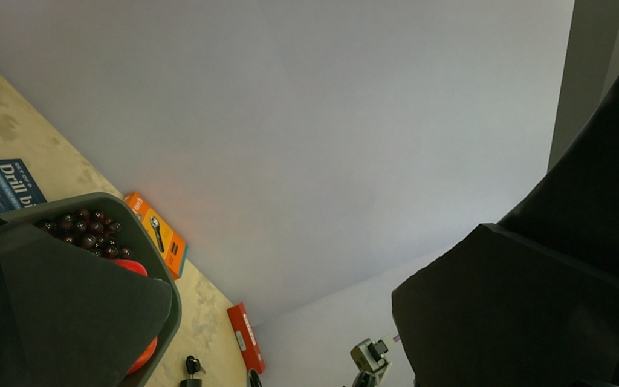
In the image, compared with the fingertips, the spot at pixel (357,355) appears lower.
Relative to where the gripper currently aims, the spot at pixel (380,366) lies 0.11 m to the right and 0.26 m down.
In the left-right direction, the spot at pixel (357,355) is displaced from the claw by 0.08 m to the right.
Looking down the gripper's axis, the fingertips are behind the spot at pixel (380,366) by 0.23 m.
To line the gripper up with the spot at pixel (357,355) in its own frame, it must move 0.27 m down.
